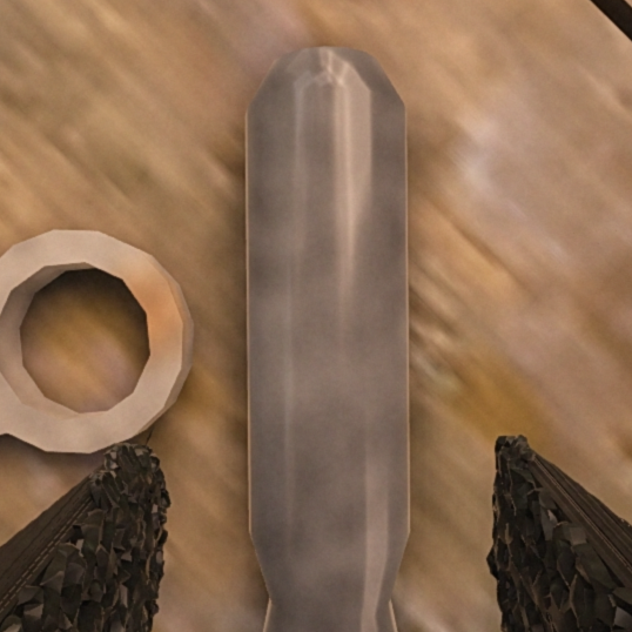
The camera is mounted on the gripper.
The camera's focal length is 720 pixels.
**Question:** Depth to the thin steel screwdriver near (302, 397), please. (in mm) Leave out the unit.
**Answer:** 96

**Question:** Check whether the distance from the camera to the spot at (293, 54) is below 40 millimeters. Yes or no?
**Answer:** No

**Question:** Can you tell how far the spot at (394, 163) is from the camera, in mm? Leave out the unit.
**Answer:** 100

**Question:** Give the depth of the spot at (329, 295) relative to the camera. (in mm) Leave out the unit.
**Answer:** 95

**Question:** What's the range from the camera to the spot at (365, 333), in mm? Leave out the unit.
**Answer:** 96

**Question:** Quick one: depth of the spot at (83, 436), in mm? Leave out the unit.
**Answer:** 110

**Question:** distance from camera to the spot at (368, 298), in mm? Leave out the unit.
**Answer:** 97

